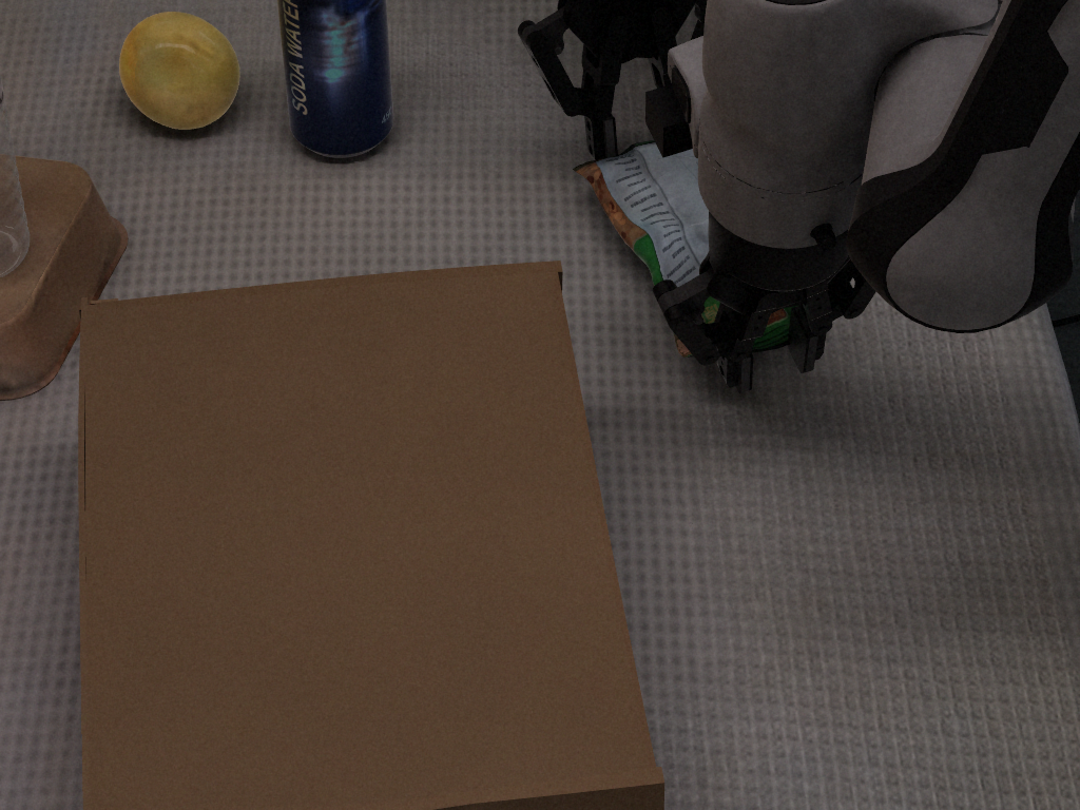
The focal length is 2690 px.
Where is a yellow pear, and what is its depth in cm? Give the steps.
Position in the image: (186, 93)
Edges: (127, 36), (230, 105)
Size in pixels = sqrt((230 - 127)^2 + (105 - 36)^2) = 124 px
Physical size ≈ 7.6 cm
Depth = focal length * physical size / size in pixels = 2690 * 7.6 / 124 = 164.9 cm
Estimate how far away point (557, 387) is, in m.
1.353
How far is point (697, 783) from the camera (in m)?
1.327
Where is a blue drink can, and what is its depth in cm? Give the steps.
Position in the image: (343, 121)
Edges: (284, 80), (391, 74)
Size in pixels = sqrt((391 - 284)^2 + (80 - 74)^2) = 107 px
Physical size ≈ 6.5 cm
Depth = focal length * physical size / size in pixels = 2690 * 6.5 / 107 = 163.4 cm
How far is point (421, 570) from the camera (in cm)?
126.6
